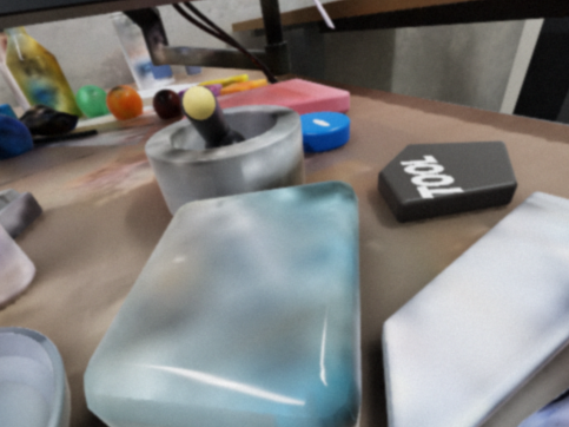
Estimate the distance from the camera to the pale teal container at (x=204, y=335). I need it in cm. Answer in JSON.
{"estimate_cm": 7.2}
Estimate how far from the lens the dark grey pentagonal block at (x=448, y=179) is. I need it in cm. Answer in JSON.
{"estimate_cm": 16.5}
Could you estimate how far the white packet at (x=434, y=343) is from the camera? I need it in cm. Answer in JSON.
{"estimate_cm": 9.4}
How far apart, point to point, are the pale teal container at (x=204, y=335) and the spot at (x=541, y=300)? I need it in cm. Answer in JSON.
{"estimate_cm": 11.3}
